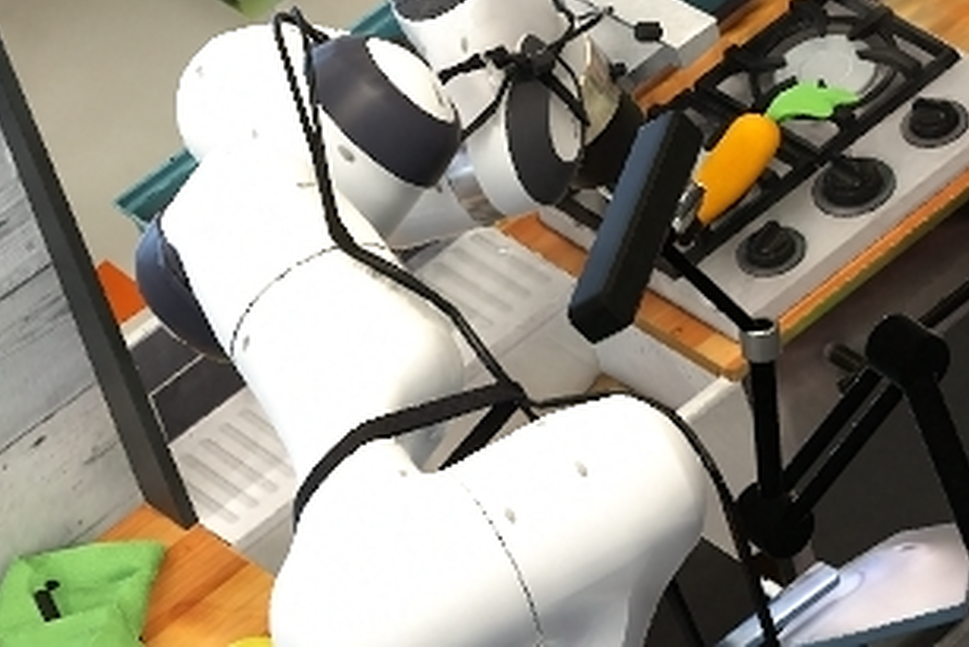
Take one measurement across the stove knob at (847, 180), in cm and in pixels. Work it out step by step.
Actual span ≈ 4.2 cm
Edges: (824, 175), (883, 188)
Span in pixels = √((883 - 824)² + (188 - 175)²) = 60 px
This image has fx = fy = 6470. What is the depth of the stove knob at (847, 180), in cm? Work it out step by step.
Distance = focal length × actual span / span in pixels = 6470 × 4.2 / 60 = 452.9 cm
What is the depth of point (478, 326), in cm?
454.9
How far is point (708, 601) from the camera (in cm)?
404.1
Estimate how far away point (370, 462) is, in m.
3.538
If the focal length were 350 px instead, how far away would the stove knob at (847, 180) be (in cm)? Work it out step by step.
Distance = focal length × actual span / span in pixels = 350 × 4.2 / 60 = 24.5 cm
